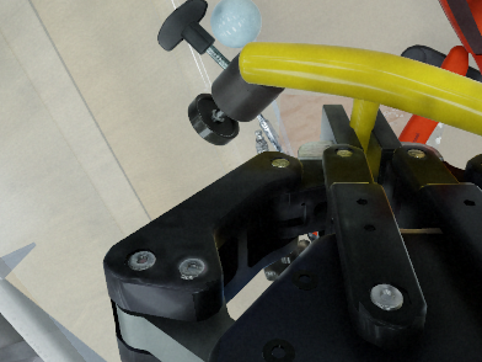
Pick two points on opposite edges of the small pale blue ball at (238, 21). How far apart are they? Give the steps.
Real size ~ 2.3 cm
Edges: (210, 21), (261, 21)
Apparent size = 261 - 210 = 51 px
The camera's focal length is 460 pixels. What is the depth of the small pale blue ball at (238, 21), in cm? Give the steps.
Depth = focal length * real size / apparent size = 460 * 2.3 / 51 = 20.7 cm
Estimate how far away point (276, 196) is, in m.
0.116
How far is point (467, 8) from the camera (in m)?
0.172
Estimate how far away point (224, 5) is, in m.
0.206
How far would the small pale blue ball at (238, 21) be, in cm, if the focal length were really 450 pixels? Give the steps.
Depth = focal length * real size / apparent size = 450 * 2.3 / 51 = 20.3 cm
